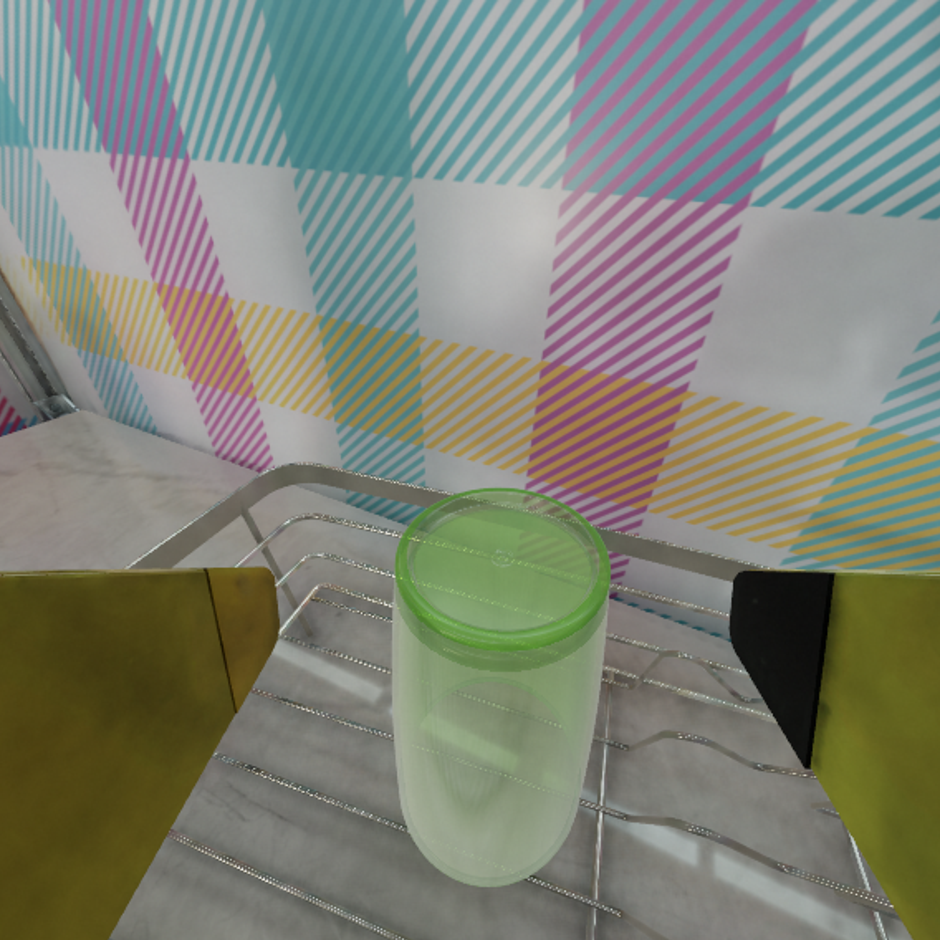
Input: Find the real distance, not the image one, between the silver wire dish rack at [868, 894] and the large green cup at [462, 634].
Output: 0.151 m.
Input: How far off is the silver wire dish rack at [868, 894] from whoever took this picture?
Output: 0.124 m.
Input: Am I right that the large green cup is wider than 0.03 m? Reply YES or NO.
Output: YES.
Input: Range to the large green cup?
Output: 0.092 m.
